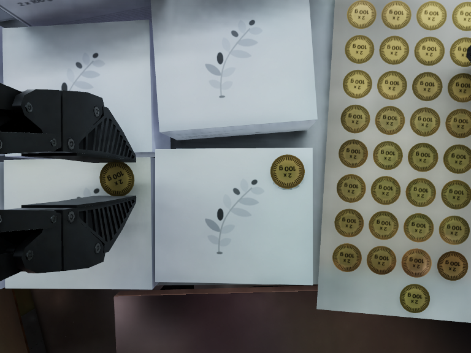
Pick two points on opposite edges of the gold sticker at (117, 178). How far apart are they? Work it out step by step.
True size: about 2.1 cm
Edge pixels: (100, 178), (134, 178)
Size in the image = 134 - 100 = 34 px
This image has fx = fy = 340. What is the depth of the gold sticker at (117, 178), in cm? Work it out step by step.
Distance = focal length * true size / size in the image = 340 * 2.1 / 34 = 21.0 cm
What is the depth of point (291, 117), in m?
0.213
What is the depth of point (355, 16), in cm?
25.2
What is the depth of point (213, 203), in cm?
21.7
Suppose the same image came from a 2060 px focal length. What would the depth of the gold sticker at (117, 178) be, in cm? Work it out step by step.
Distance = focal length * true size / size in the image = 2060 * 2.1 / 34 = 127.2 cm
